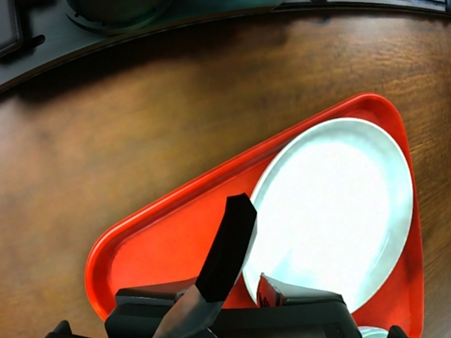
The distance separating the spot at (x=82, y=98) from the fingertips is 149 mm.
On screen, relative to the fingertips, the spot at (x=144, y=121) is higher.
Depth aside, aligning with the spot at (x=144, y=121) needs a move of 60 mm left and 92 mm up.
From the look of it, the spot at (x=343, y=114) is 221 mm from the camera.
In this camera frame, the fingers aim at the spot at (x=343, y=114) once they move up.
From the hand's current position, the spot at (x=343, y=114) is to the right.
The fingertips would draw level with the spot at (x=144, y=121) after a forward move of 38 mm.
